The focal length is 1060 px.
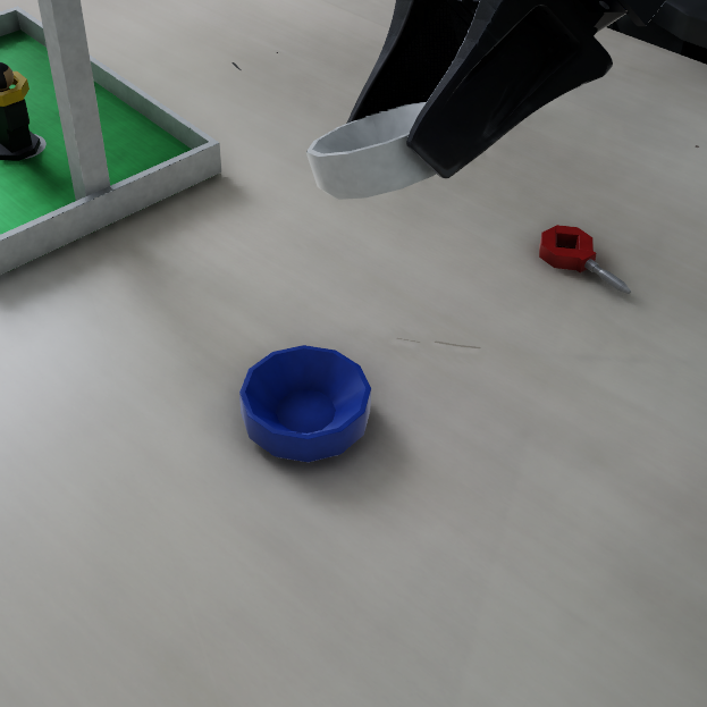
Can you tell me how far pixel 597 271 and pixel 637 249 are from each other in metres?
0.039

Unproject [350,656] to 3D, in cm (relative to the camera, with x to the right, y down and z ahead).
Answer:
(-0.1, 11.6, 40.7)

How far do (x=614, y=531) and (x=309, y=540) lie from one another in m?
0.129

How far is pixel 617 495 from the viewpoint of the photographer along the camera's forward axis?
1.532 feet

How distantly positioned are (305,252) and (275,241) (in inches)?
0.79

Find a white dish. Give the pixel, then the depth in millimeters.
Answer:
[361, 161], 390 millimeters

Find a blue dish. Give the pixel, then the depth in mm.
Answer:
(331, 400), 497 mm

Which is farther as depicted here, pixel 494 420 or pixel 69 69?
pixel 69 69

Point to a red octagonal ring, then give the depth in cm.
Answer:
(580,262), 57.3 cm

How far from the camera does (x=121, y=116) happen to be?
671mm

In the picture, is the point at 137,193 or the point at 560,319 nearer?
the point at 560,319

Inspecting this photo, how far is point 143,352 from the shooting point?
1.724 ft

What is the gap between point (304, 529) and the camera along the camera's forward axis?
0.450 metres

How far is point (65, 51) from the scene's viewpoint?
1.718 feet

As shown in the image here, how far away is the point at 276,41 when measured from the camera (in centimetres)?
76.3

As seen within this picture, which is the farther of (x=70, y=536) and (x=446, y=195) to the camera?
(x=446, y=195)

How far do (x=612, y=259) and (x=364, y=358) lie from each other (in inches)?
6.29

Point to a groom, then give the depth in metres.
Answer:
(6, 144), 0.632 metres

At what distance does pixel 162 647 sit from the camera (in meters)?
0.408

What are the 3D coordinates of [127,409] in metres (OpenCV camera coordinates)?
(-0.106, 0.026, 0.498)

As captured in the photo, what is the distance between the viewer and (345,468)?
1.557 feet
